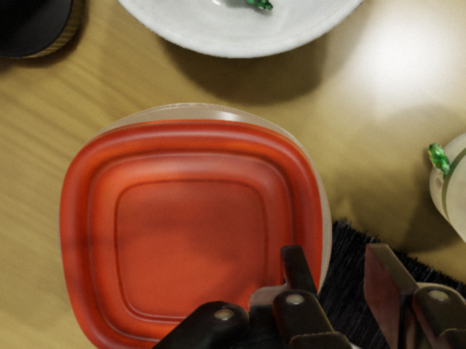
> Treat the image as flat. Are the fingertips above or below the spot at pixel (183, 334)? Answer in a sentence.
In the image, the fingertips are above the spot at pixel (183, 334).
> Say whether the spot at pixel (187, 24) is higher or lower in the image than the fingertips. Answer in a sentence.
The spot at pixel (187, 24) is higher in the image.
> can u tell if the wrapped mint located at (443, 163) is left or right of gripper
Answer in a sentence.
Relative to my fingers, the wrapped mint located at (443, 163) is on my right.
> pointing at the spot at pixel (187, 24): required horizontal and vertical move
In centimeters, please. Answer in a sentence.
You point straight at the spot at pixel (187, 24) after moving 5.8 cm left and 9.0 cm up.
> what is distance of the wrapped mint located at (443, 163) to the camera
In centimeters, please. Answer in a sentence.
The wrapped mint located at (443, 163) has a depth from the camera of 24.9 cm.
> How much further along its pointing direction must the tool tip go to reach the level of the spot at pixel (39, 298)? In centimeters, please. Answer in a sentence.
Along the gripper's pointing direction, the spot at pixel (39, 298) lies ahead of the fingertips by 11.6 cm.
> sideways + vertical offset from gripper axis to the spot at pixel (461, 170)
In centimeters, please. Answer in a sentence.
To aim the arm at the spot at pixel (461, 170), jog it 8.0 cm right and 1.8 cm up.
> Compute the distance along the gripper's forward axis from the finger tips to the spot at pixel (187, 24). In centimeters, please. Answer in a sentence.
The spot at pixel (187, 24) lies ahead of the gripper tips, along the gripper axis, by 8.8 cm.
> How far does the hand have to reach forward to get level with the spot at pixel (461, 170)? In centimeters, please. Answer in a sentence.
The approach depth from the fingertips to the spot at pixel (461, 170) is about 7.5 cm.
